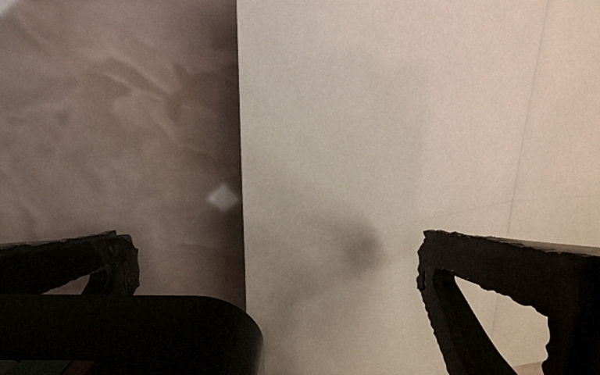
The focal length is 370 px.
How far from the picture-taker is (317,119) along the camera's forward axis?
110 millimetres

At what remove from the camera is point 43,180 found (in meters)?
0.128

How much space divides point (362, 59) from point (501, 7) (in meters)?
0.066

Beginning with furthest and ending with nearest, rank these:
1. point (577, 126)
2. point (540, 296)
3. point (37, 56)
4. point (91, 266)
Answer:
point (577, 126), point (37, 56), point (91, 266), point (540, 296)

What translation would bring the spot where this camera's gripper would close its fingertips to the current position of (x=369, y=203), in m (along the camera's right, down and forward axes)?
(0.031, -0.017, 0.011)

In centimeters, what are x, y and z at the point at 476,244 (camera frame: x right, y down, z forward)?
(3.8, 1.2, 7.9)

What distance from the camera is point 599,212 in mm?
183

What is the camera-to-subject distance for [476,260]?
0.079m

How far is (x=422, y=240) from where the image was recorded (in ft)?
0.478

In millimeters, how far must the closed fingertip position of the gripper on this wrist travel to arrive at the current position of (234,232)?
36

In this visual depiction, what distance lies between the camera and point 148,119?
130mm

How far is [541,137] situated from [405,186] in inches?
3.08

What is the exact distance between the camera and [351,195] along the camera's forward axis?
0.405 feet

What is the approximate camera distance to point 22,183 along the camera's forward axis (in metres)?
0.127

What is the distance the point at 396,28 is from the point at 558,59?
0.289 ft

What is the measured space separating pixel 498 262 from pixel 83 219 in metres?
0.133

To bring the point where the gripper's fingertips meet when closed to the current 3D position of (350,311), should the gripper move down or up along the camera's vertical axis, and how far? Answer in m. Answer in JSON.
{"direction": "down", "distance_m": 0.023}

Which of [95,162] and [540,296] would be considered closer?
[540,296]

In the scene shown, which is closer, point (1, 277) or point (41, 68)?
point (1, 277)

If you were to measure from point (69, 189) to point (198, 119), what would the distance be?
0.168 feet

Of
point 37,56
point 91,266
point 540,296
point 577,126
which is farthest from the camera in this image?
point 577,126

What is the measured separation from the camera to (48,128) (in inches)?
4.90

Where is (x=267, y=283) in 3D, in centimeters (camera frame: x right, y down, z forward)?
(-1.0, 3.0, 11.5)

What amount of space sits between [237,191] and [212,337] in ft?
0.373

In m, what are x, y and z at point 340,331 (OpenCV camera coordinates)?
(0.015, 0.052, 0.134)

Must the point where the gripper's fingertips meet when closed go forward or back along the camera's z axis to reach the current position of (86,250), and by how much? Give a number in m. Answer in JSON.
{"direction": "back", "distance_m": 0.026}

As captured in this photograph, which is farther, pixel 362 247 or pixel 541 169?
pixel 541 169
